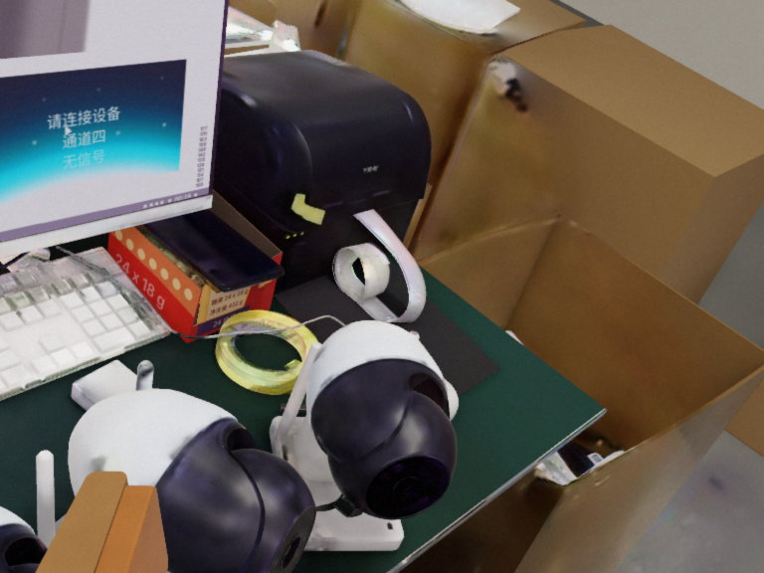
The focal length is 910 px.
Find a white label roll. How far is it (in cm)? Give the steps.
Pixel: (369, 262)
Endpoints: (350, 296), (406, 249)
Size in pixels = sqrt((406 - 350)^2 + (296 - 249)^2) = 73 px
Real size ≈ 8.9 cm
Distance from the camera = focal length * real size / size in pixels = 910 * 8.9 / 73 = 110.9 cm
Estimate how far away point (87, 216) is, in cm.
83.0
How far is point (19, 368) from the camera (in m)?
0.82
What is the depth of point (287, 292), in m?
1.05
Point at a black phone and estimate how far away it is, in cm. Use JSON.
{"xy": [250, 264], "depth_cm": 94.2}
